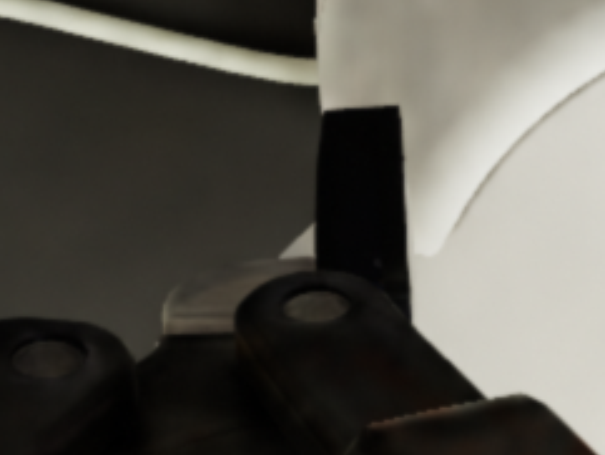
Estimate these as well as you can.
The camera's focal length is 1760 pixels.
Operator: Between pixel [337, 89] and pixel [43, 46], how much farther out is the latter? Measure in inches. A rough figure will do.
Robot: Approximately 4 in
Operator: Estimate the real-world distance between pixel [596, 285] and pixel [51, 242]. Measure in inches. A rough figure will do.
Robot: Approximately 9 in
Operator: Quick one: pixel [287, 147] nearer the lens than pixel [596, 285]?
Robot: No
Operator: In this image, is pixel [51, 242] over 7.8 in away from the camera?
Robot: Yes
